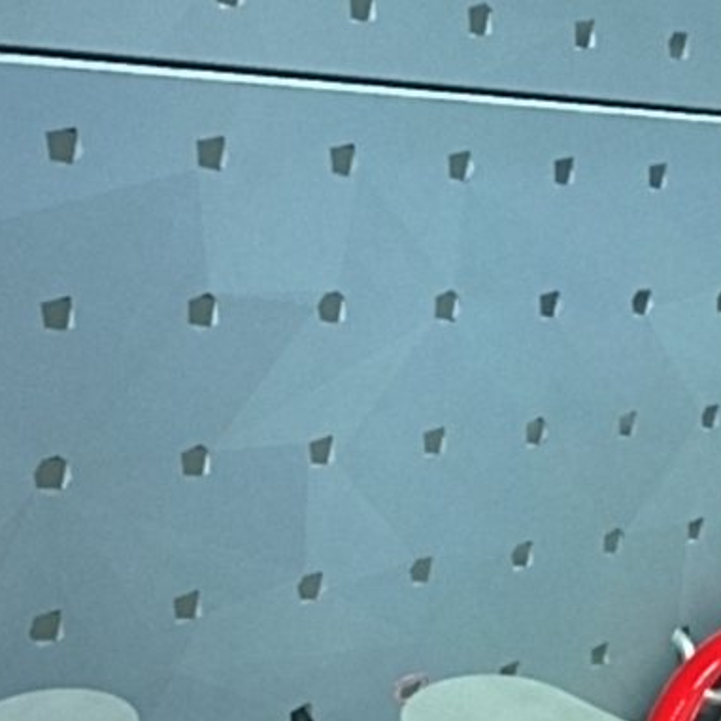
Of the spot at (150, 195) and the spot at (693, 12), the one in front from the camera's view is the spot at (150, 195).
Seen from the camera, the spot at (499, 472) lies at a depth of eleven inches.
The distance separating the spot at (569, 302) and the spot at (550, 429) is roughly one inch.
